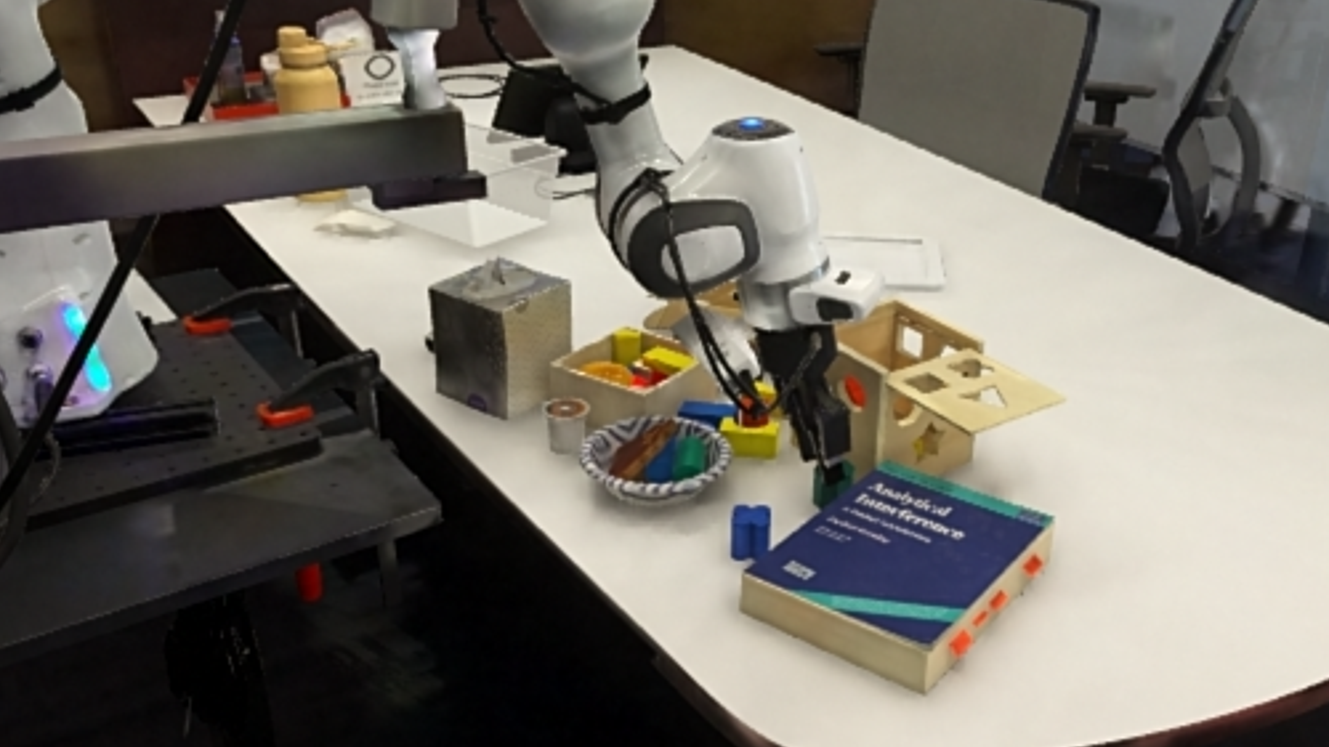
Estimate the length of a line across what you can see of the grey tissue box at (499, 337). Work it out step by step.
Actual size ~ 15.0 cm
Edge pixels: (433, 337), (571, 337)
Apparent size = 571 - 433 = 138 px
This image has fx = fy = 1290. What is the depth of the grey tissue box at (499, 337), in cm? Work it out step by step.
Depth = focal length * actual size / apparent size = 1290 * 15.0 / 138 = 140.2 cm
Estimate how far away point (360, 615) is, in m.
2.317
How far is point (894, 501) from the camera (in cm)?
121.7
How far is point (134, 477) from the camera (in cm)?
98.4
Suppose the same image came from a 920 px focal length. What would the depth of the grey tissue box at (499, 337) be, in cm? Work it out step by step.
Depth = focal length * actual size / apparent size = 920 * 15.0 / 138 = 100.0 cm
